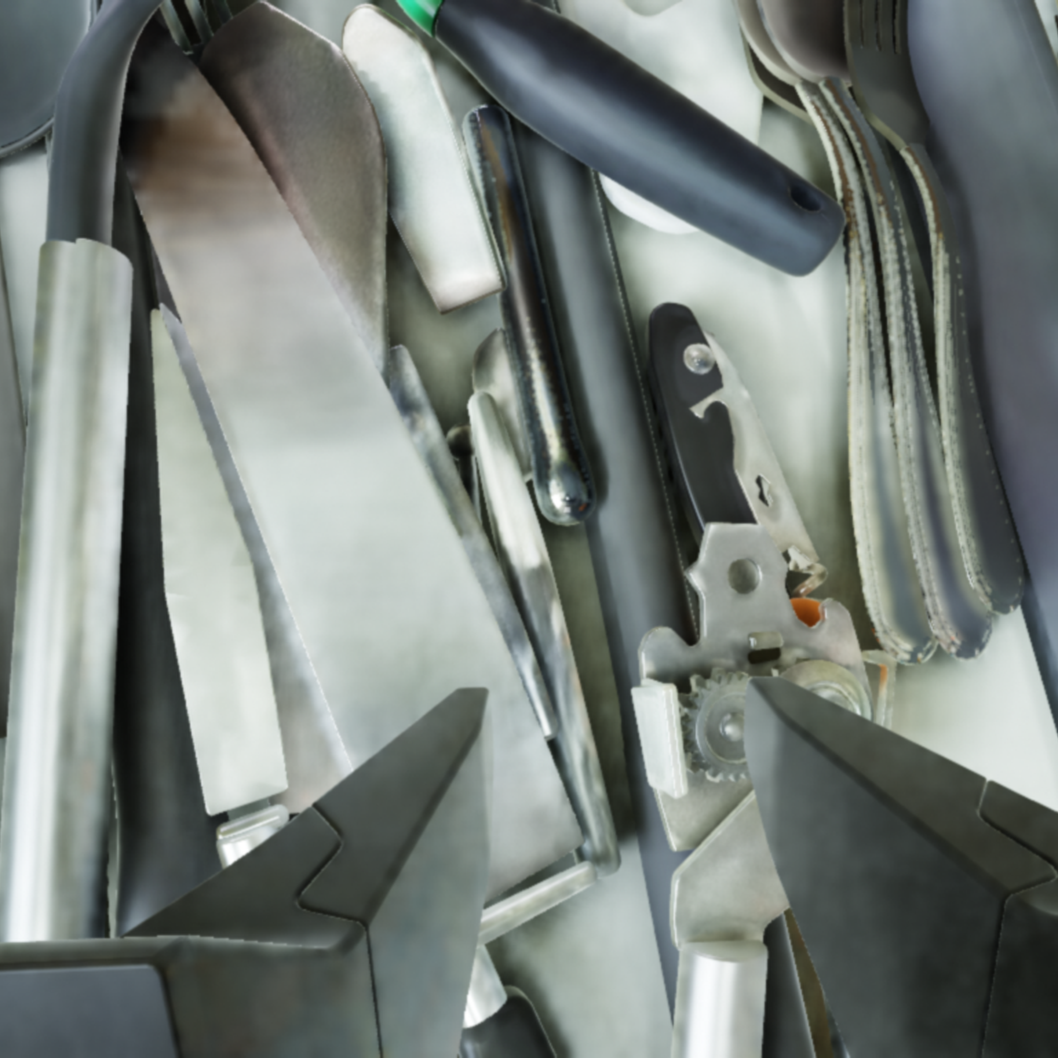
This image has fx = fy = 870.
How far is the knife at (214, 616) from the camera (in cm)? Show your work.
Actual size ~ 9.6 cm
Opposite edges: (167, 328), (246, 804)
Size in pixels = sqrt((246 - 167)**2 + (804 - 328)**2) = 483 px
Distance = focal length * actual size / size in pixels = 870 * 9.6 / 483 = 17.3 cm
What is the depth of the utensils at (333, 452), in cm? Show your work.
Actual size ~ 3.6 cm
Opposite edges: (244, 488), (404, 424)
Size in pixels = sqrt((404 - 244)**2 + (488 - 424)**2) = 172 px
Distance = focal length * actual size / size in pixels = 870 * 3.6 / 172 = 18.2 cm
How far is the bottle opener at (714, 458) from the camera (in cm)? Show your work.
Actual size ~ 2.4 cm
Opposite edges: (673, 476), (767, 435)
Size in pixels = sqrt((767 - 673)**2 + (476 - 435)**2) = 103 px
Distance = focal length * actual size / size in pixels = 870 * 2.4 / 103 = 20.3 cm
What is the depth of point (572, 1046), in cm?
18.4
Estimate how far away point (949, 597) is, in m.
0.21
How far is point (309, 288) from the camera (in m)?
0.19
